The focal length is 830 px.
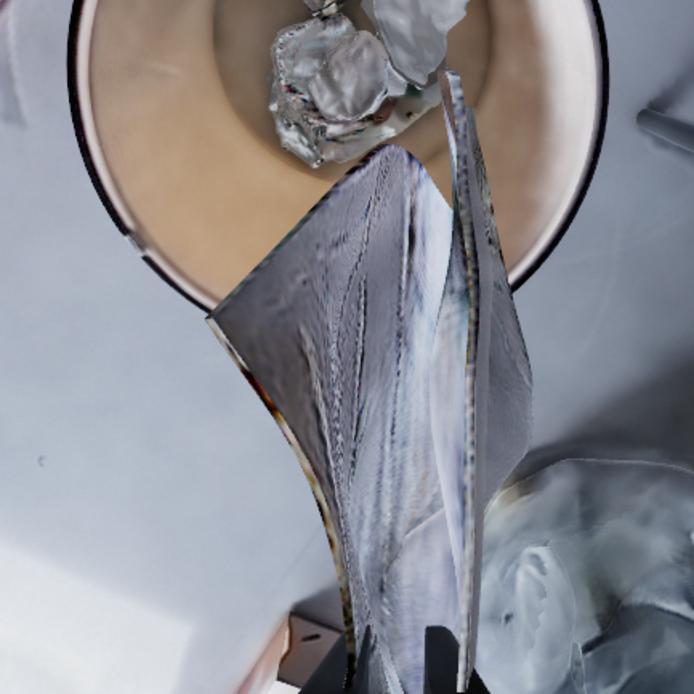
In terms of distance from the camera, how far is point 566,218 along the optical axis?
1.330 ft

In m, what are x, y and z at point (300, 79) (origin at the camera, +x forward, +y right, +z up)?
(0.578, -0.031, 0.182)

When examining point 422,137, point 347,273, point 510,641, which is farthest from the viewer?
point 510,641

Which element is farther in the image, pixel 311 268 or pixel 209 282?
pixel 209 282

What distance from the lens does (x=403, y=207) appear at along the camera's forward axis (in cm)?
12.2

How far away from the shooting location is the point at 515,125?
0.520 metres

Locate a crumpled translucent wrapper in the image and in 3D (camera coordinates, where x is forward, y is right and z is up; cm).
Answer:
[407,34], at (56.7, 4.1, 20.9)

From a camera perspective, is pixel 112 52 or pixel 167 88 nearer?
pixel 112 52

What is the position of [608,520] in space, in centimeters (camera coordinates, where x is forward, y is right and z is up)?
(84.7, 27.1, -18.0)

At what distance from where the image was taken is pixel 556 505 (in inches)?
35.31

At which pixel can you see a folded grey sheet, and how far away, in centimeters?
(380,371), 13.5 centimeters

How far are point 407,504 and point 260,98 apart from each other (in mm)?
515

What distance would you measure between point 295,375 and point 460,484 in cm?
4.7

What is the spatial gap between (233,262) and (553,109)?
195mm

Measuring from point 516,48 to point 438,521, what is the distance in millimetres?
440

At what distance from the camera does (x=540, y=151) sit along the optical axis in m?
0.459

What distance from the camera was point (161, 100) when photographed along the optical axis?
50.1 cm

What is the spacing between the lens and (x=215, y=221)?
50.3 centimetres

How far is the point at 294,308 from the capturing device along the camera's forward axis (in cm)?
8.3
